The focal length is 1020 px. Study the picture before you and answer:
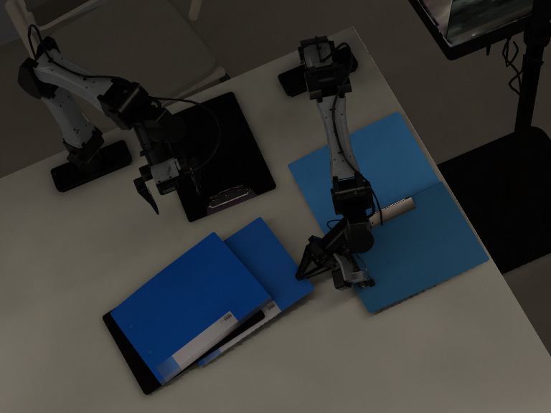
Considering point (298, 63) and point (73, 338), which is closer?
point (73, 338)

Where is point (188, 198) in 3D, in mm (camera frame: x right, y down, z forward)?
(-211, -20, 2471)

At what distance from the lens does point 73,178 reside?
252.4 centimetres

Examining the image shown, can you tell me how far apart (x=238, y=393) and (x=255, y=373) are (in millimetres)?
58

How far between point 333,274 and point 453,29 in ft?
2.179

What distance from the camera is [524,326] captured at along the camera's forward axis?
87.09 inches

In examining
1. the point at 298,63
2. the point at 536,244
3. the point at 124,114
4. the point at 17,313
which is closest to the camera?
the point at 124,114

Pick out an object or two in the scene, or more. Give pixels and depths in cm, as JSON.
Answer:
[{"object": "blue folder", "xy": [194, 285], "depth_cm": 230.7}]

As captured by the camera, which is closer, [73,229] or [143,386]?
[143,386]

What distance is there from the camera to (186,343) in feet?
7.334

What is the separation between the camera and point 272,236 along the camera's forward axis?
235.1cm

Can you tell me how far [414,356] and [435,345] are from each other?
53 mm

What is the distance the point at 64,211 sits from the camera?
8.210 ft

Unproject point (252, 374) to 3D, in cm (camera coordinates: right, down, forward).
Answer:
(-4.9, 36.8, 223.3)

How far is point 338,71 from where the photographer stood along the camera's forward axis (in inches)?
87.29

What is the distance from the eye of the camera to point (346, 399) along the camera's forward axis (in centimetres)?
217.9

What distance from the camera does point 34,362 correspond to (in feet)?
7.581

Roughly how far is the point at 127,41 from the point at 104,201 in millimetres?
799
